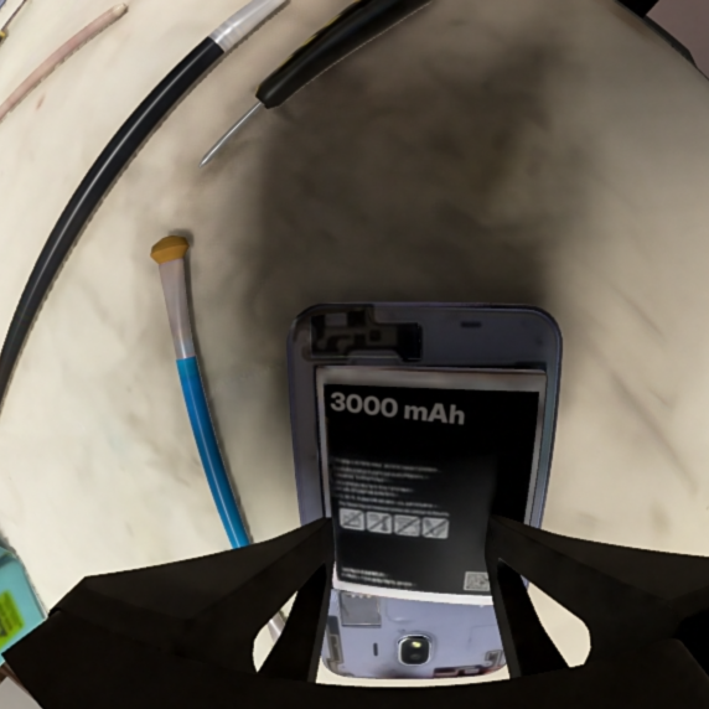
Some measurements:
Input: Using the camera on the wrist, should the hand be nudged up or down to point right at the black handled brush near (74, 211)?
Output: up
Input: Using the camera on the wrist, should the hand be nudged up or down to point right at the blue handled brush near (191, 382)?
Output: up
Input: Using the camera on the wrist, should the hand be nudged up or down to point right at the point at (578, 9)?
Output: up
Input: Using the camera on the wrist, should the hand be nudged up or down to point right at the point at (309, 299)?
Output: up
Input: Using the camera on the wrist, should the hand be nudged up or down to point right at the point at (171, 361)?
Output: up
